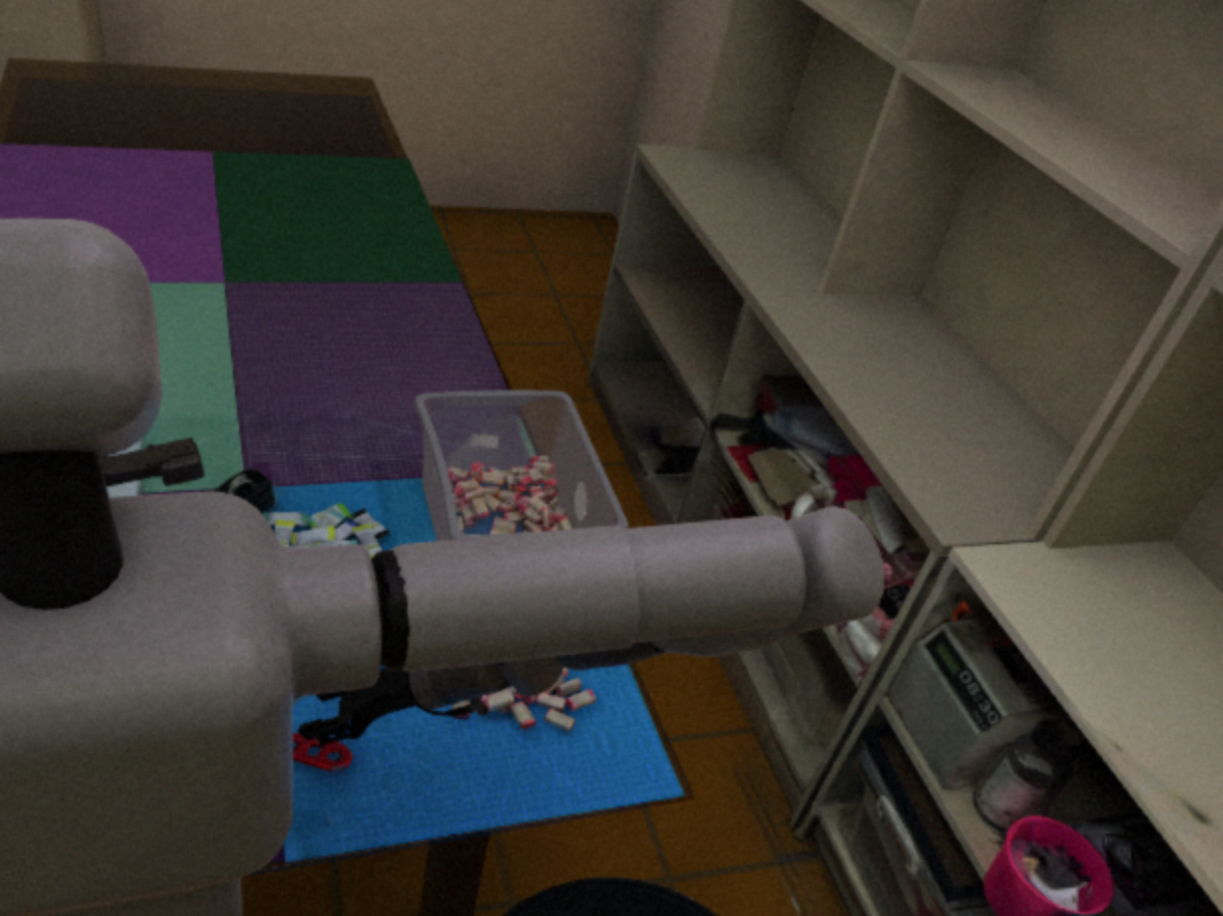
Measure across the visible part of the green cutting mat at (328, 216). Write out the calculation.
Actual size ~ 44.6 cm
Edges: (218, 216), (433, 216)
Size in the image = 433 - 218 = 215 px
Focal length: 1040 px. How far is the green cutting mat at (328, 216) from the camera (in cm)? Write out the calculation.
Depth = focal length * actual size / size in the image = 1040 * 44.6 / 215 = 215.7 cm
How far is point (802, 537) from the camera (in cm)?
77.0
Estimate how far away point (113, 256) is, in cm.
53.8
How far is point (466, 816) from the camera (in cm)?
112.5
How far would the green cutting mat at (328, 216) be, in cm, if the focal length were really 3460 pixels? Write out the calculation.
Depth = focal length * actual size / size in the image = 3460 * 44.6 / 215 = 717.7 cm
